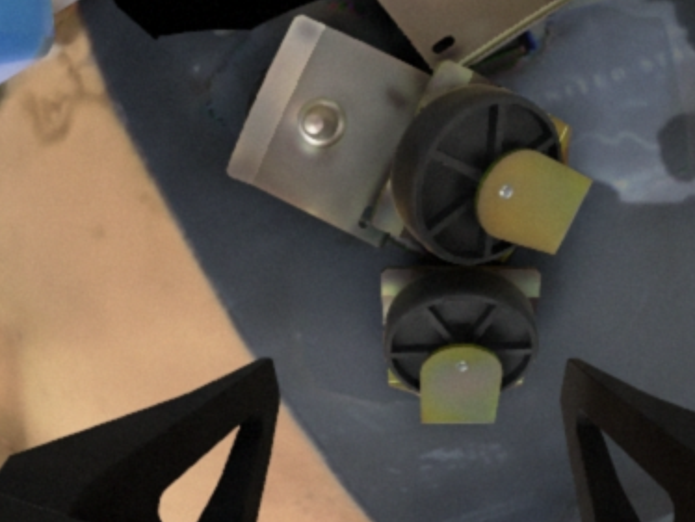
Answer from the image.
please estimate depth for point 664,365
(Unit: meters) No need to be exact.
0.16 m

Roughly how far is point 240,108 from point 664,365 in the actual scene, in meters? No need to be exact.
0.19 m

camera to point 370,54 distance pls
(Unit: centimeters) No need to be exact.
13 cm

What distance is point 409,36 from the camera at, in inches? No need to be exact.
5 in

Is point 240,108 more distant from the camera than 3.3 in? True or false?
true

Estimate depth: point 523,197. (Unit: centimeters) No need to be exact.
12 cm

